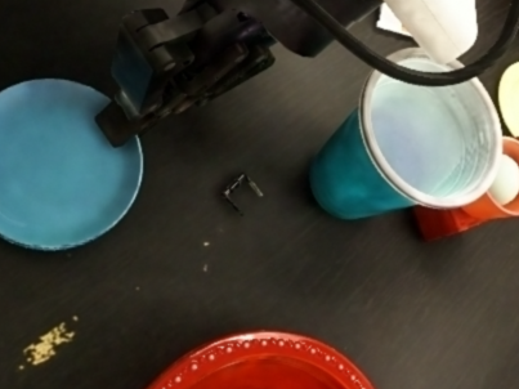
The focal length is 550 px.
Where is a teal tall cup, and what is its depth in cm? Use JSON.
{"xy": [464, 133], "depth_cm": 36.2}
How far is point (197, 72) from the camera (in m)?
0.289
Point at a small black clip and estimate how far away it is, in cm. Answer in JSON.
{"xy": [238, 180], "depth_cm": 38.3}
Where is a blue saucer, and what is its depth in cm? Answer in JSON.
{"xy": [57, 178], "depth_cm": 32.4}
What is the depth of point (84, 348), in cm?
32.7
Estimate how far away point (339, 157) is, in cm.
35.4
